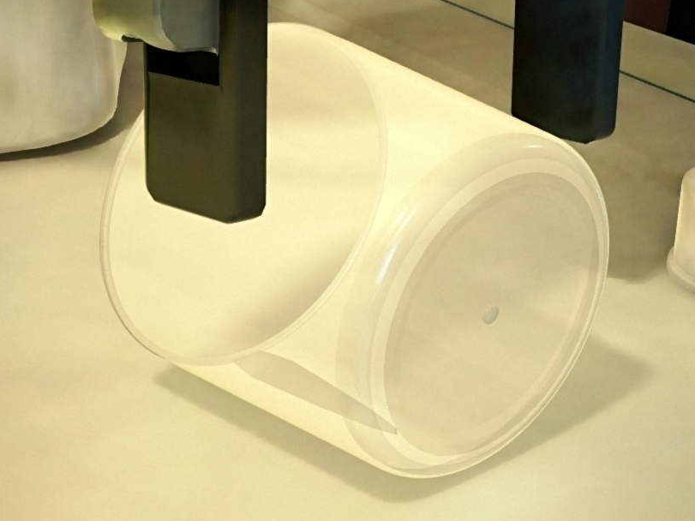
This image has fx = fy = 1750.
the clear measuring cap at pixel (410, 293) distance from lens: 26 centimeters
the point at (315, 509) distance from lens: 28 centimeters
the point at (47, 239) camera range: 38 centimeters
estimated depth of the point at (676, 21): 133 centimeters
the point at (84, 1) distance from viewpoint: 42 centimeters
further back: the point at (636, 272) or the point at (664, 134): the point at (664, 134)
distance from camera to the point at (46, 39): 42 centimeters
